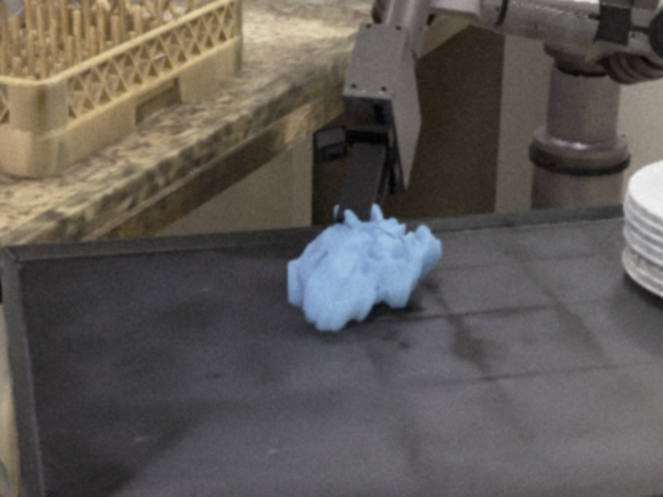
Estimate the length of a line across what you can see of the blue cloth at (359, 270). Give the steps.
Physical span ≈ 11.6 cm
Opposite edges: (306, 320), (405, 230)
Span in the image = sqrt((405 - 306)^2 + (320 - 230)^2) = 134 px
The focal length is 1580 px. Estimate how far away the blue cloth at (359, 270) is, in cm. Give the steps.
Distance from the camera = focal length * physical span / span in the image = 1580 * 11.6 / 134 = 136.8 cm
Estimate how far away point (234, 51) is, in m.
2.094
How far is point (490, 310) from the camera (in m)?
1.343
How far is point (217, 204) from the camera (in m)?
3.059
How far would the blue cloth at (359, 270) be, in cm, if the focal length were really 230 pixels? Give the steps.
Distance from the camera = focal length * physical span / span in the image = 230 * 11.6 / 134 = 19.9 cm
